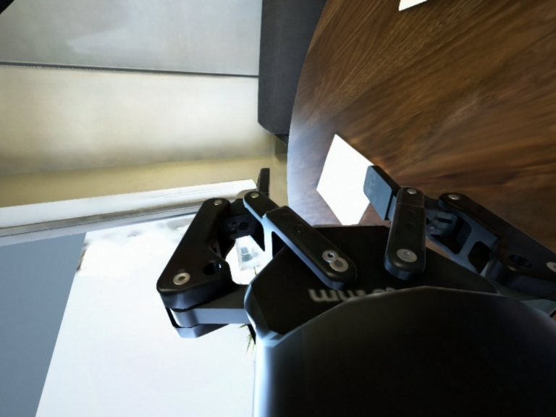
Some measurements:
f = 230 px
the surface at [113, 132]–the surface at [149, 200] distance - 46.2 centimeters
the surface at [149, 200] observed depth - 134.6 centimeters
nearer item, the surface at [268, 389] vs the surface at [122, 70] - The surface at [268, 389]
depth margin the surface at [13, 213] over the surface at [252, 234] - 98.2 centimeters
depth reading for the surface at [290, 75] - 127.2 centimeters
